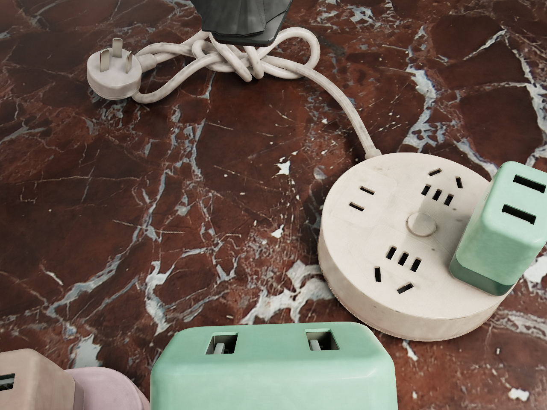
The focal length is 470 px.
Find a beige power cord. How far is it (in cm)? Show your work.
Position in the image: (121, 72)
Endpoints: (87, 75), (319, 52)
Apparent size = sqrt((319 - 87)**2 + (75 - 52)**2) = 233 px
True size ~ 16.2 cm
Depth = focal length * true size / apparent size = 470 * 16.2 / 233 = 32.7 cm
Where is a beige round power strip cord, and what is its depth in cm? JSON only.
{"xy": [366, 137], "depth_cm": 29.0}
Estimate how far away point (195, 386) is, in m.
0.071
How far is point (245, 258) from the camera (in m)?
0.260
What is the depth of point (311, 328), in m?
0.091
